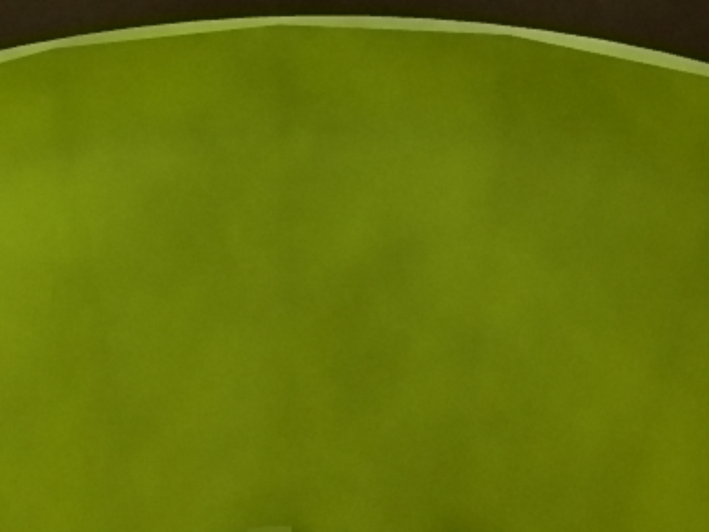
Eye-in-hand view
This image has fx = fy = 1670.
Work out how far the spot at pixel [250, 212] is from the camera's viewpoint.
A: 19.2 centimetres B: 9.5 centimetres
B
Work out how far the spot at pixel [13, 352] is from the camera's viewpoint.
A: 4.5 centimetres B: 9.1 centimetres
B
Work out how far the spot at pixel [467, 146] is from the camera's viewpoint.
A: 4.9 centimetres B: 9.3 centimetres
B
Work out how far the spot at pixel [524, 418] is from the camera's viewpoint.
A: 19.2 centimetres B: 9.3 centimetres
B
